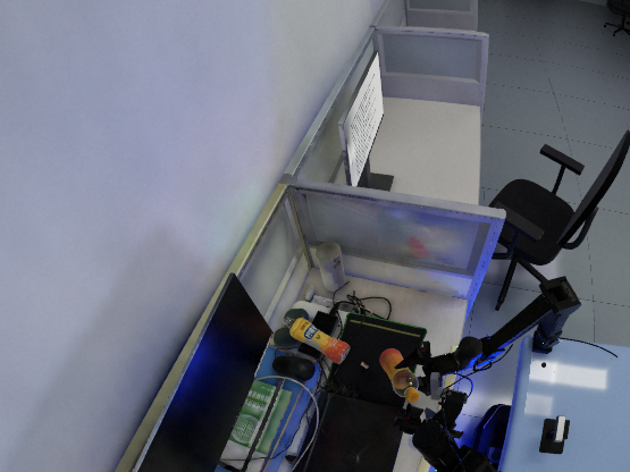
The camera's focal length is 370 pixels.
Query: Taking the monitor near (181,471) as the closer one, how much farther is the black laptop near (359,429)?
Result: That's about 318 millimetres.
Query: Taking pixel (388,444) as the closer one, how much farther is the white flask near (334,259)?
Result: That's about 290 millimetres.
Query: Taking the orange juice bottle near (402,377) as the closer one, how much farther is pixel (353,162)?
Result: That's about 393 millimetres.
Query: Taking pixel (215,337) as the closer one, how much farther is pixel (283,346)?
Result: That's about 472 millimetres.
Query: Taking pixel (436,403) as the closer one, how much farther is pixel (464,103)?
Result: That's about 916 millimetres.
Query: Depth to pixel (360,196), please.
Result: 1037 millimetres, roughly.
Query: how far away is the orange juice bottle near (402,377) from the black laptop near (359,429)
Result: I'd say 244 millimetres.
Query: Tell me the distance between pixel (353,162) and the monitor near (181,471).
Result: 1043 millimetres
